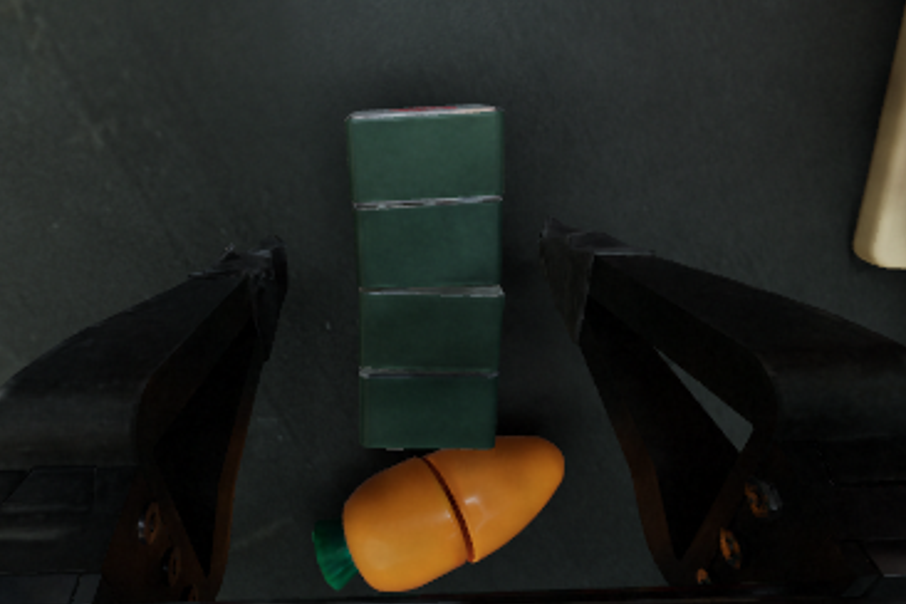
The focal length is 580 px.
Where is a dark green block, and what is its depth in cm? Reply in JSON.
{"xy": [422, 261], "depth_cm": 14.4}
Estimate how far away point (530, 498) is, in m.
0.17
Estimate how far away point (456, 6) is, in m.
0.17
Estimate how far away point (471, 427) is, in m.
0.16
